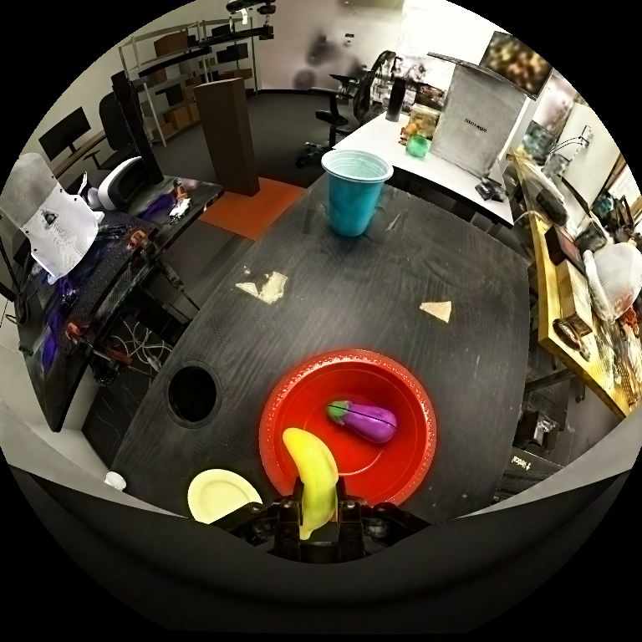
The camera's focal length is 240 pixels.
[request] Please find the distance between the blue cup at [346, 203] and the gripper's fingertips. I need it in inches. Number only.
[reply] 12.9
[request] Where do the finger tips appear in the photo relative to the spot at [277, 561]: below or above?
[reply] above
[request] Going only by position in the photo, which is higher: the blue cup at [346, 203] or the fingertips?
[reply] the blue cup at [346, 203]
